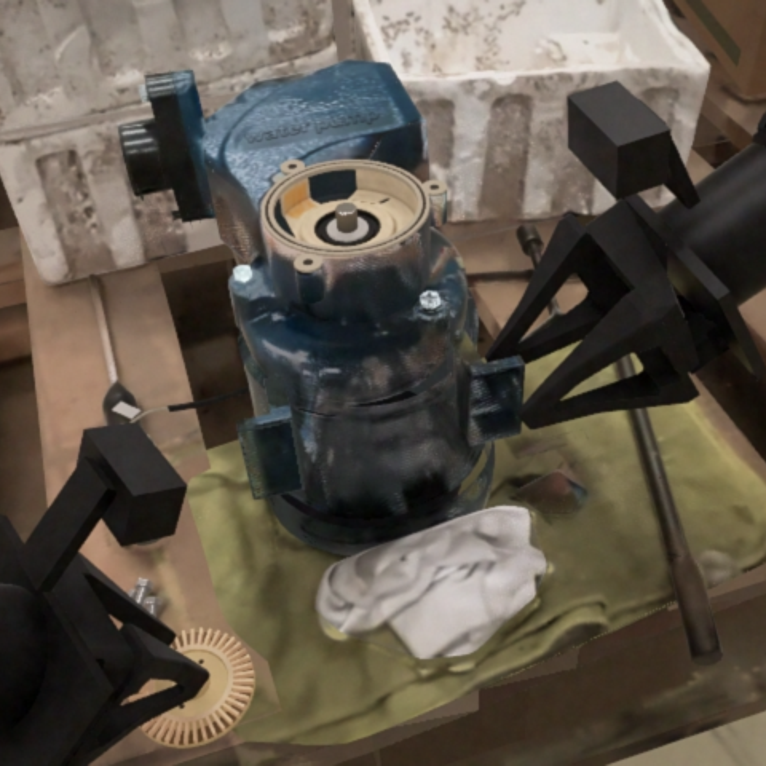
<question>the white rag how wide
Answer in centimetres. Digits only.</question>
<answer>6.4</answer>
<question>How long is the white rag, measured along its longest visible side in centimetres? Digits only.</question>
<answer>11.2</answer>
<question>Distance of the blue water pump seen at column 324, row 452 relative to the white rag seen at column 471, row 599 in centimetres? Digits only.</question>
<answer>10.1</answer>
